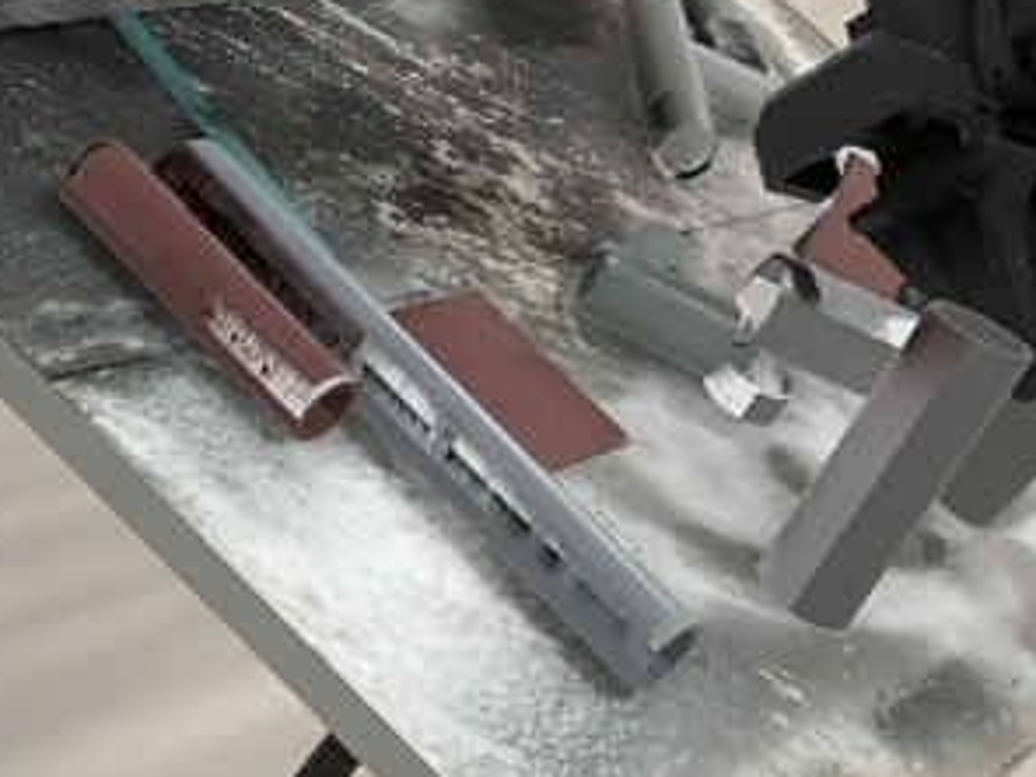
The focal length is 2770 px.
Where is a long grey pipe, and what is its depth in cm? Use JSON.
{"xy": [628, 645], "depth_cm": 72.3}
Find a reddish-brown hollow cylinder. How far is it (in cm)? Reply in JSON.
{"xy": [124, 183], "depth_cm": 74.9}
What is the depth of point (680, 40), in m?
1.05
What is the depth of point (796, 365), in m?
0.93
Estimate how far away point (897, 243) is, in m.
0.86
